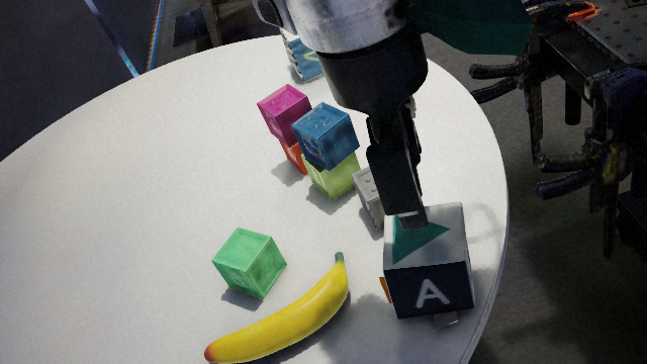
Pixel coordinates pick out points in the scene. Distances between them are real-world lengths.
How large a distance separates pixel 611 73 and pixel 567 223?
3.075 feet

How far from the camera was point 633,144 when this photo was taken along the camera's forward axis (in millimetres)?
628

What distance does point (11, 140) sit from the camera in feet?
5.095

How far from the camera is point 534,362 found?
4.019ft

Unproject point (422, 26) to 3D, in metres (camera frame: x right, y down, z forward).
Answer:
(0.065, -0.102, 0.357)

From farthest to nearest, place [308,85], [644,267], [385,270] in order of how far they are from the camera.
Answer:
[644,267] > [308,85] > [385,270]

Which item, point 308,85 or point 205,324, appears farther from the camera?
point 308,85

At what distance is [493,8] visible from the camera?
1.067 ft

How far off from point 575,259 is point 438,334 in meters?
1.001

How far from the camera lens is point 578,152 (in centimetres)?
69.8

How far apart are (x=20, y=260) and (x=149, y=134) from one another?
0.296 meters

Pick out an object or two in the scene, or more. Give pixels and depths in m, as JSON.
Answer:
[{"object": "white toy cube", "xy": [433, 282], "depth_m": 0.505}, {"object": "blue cube", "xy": [321, 140], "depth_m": 0.646}, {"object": "green cube", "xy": [249, 267], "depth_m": 0.596}, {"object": "yellow banana", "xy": [244, 346], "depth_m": 0.553}]

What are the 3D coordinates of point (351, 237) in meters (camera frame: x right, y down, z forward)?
(0.034, 0.067, 0.656)

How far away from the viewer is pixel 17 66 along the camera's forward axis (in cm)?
172.8

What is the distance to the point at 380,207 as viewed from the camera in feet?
2.065

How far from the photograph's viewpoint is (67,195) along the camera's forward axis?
3.029 feet

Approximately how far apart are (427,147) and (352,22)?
419mm

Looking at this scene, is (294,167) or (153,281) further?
(294,167)
